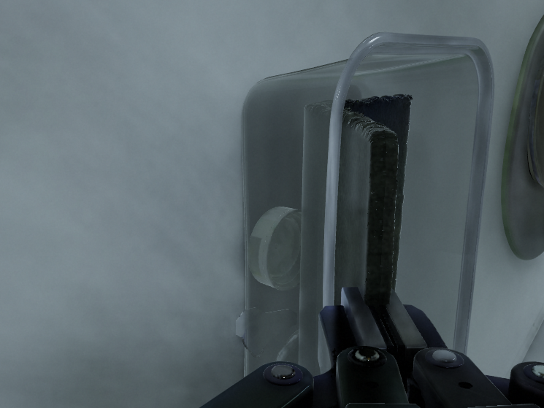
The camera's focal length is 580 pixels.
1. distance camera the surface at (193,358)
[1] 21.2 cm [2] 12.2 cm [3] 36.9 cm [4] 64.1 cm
[1] 21.2 cm
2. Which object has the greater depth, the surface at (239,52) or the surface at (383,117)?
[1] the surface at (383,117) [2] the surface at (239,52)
[1] the surface at (383,117)
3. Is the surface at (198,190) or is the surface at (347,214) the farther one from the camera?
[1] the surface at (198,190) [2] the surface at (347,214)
[1] the surface at (198,190)
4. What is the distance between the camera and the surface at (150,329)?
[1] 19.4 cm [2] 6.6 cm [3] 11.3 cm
[1] 19.4 cm
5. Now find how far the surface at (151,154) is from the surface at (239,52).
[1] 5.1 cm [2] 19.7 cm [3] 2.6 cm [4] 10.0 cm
[1] 5.1 cm
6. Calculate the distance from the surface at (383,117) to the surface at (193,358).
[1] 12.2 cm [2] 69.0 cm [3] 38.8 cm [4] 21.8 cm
[1] 12.2 cm
